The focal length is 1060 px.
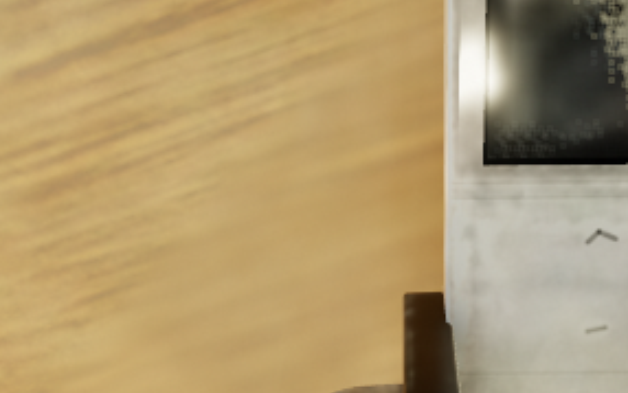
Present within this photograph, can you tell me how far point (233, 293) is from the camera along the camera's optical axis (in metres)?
0.239

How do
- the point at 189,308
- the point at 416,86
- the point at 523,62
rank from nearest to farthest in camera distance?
the point at 523,62 < the point at 416,86 < the point at 189,308

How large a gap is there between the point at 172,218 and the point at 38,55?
1.72 inches

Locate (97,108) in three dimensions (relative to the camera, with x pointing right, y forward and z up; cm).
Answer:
(-4.5, 22.7, 1.8)

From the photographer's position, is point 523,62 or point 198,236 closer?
point 523,62

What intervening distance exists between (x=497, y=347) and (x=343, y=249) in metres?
0.086

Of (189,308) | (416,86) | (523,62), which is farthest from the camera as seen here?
(189,308)

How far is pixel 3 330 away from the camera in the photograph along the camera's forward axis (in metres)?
0.246

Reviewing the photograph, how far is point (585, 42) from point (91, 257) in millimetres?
137

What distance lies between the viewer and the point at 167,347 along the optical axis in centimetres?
24.5

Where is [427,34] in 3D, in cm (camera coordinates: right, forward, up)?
(2.3, 21.7, 3.3)

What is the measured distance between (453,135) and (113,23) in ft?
0.336

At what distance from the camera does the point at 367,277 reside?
23.6 centimetres

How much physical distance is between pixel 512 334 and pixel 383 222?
8.3 centimetres

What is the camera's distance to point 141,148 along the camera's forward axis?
229 mm

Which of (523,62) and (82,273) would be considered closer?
(523,62)

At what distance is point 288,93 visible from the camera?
0.732 ft

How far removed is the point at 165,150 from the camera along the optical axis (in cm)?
22.9

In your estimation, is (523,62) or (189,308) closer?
(523,62)

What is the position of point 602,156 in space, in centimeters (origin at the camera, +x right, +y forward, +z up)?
(3.9, 14.1, 0.5)

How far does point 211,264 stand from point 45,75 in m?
0.053

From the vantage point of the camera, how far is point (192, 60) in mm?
222

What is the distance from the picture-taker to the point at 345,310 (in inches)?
9.41
